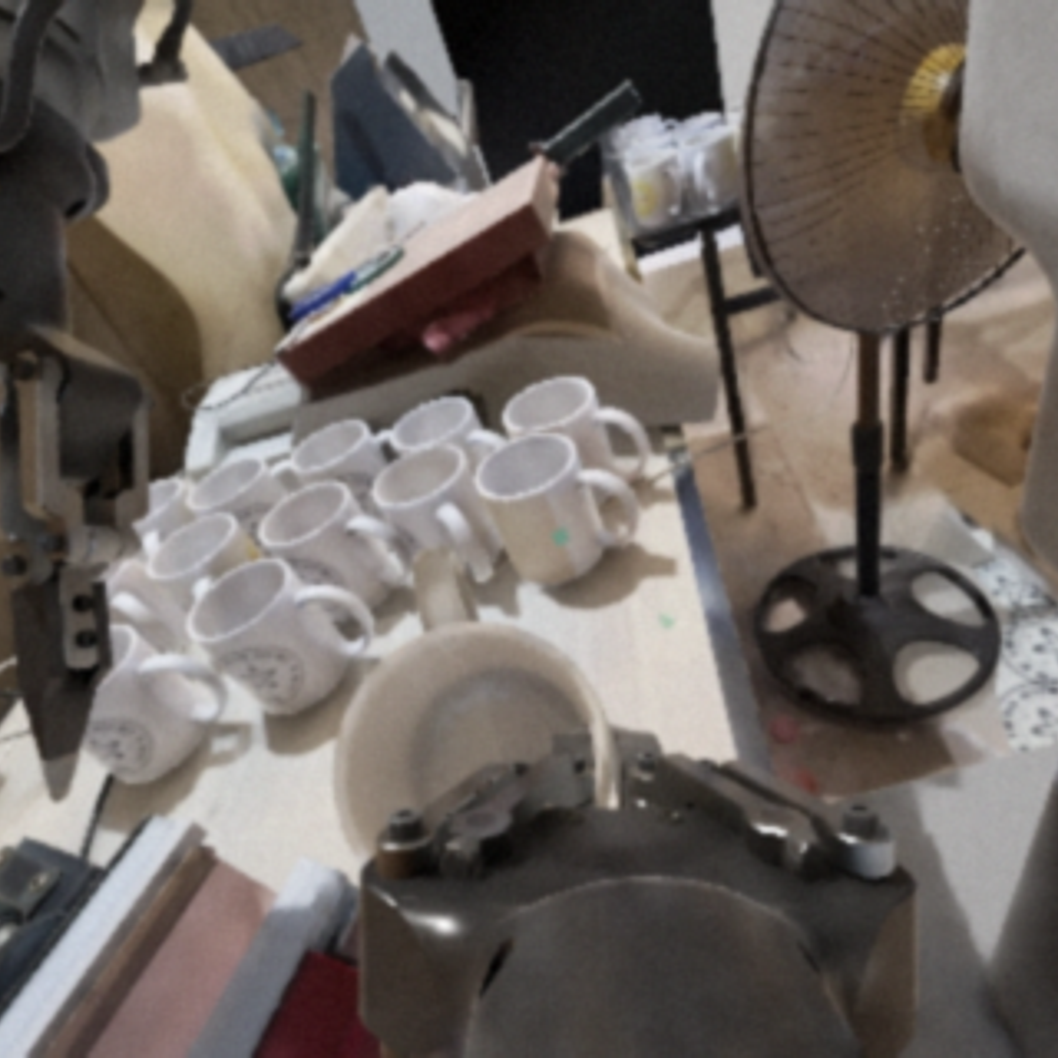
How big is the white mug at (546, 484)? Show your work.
Physical span ≈ 12.2 cm
Edges: (519, 440), (594, 564)
Apparent span = √((594 - 519)² + (564 - 440)²) = 145 px
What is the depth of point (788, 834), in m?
0.109
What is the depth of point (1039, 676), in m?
1.067
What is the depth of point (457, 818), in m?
0.118
